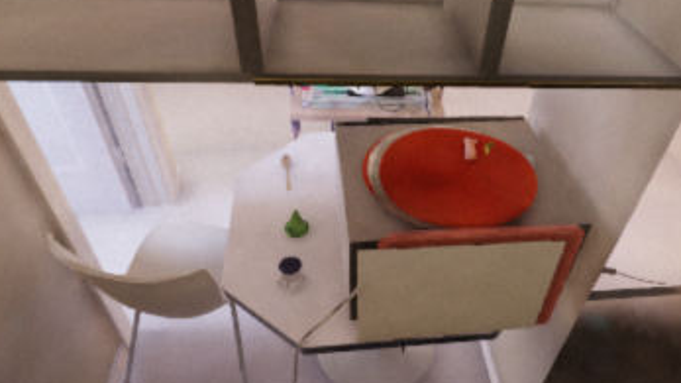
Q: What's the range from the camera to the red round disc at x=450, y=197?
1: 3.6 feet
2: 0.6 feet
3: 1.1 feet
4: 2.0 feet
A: 1: 3.6 feet
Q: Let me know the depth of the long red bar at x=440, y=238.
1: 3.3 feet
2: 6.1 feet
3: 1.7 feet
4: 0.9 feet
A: 1: 3.3 feet
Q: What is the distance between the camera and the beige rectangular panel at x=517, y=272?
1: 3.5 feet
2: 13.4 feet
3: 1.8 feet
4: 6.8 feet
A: 1: 3.5 feet
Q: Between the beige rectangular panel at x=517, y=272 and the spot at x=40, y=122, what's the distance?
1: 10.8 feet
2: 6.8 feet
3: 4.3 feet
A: 2: 6.8 feet
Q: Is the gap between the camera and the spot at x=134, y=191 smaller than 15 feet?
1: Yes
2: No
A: 1: Yes
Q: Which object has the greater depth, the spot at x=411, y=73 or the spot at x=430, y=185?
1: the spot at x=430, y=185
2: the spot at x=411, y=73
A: 1: the spot at x=430, y=185
